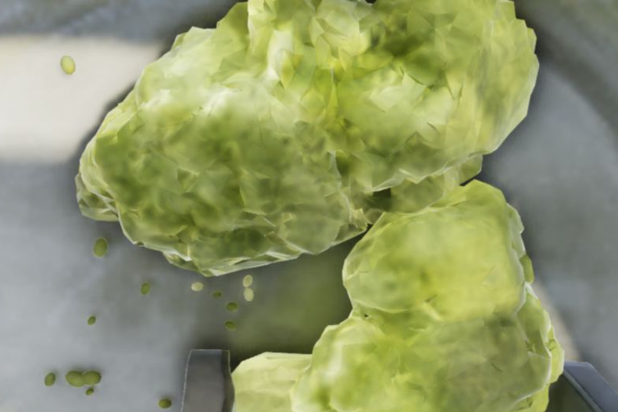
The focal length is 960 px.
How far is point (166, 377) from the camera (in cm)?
17.6
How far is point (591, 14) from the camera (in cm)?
14.9
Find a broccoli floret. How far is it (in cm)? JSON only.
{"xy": [330, 99], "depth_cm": 12.4}
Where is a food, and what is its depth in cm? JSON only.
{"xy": [446, 348], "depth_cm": 13.3}
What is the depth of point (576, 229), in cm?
16.5
